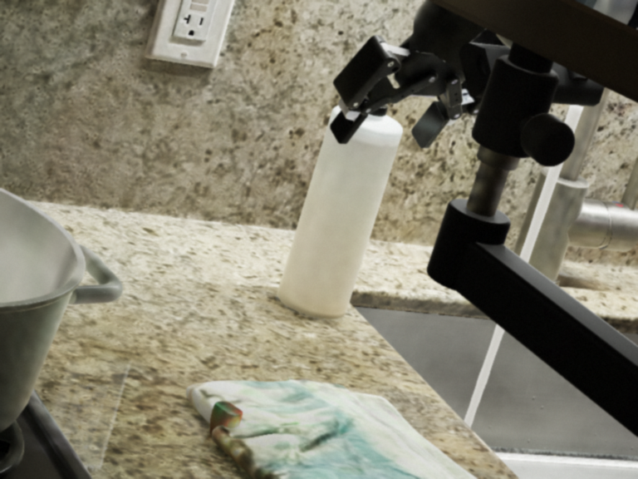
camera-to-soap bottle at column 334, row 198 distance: 192 centimeters
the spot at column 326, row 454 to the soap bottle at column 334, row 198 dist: 32 centimeters
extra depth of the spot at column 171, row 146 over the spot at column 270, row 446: 42 centimeters
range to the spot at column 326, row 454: 166 centimeters
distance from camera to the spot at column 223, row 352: 182 centimeters
